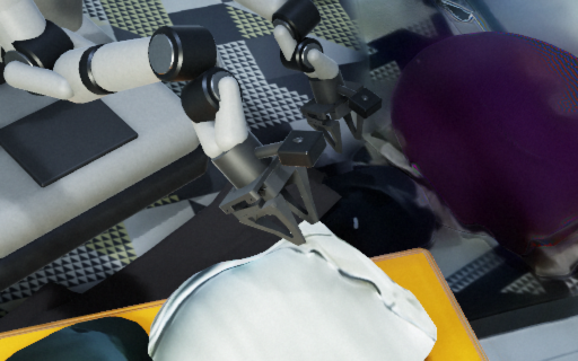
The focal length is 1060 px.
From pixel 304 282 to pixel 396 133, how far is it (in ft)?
2.77

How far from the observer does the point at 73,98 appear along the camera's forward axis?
4.524 feet

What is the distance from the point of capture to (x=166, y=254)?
1.91m

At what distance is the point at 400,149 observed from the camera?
212.9 cm

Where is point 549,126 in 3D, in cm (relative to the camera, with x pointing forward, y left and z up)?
(192.6, -47.1, 9.7)

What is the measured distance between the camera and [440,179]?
202.9 cm

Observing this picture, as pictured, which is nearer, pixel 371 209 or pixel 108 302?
pixel 108 302

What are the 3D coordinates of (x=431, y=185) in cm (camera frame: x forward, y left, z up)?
(208.1, -27.9, -1.0)

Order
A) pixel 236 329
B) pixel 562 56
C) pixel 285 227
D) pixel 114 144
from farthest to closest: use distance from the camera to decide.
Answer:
pixel 562 56 > pixel 285 227 > pixel 114 144 > pixel 236 329

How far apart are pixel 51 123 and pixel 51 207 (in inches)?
6.68

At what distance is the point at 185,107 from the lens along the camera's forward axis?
1236 mm

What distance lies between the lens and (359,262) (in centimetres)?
136.1

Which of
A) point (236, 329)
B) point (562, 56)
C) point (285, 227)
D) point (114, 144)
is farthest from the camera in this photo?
point (562, 56)

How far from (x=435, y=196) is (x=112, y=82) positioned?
0.92 meters

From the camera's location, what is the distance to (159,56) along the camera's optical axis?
1.22 m

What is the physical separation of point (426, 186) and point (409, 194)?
57 millimetres

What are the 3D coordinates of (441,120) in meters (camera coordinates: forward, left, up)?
(2.039, -0.293, 0.116)

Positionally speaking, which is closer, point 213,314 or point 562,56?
point 213,314

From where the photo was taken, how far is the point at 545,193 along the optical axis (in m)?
1.91

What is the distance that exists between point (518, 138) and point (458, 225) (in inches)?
8.53

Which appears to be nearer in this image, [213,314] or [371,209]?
[213,314]

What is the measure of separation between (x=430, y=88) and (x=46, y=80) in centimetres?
96.7

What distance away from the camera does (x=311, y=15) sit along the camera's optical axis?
172.8cm
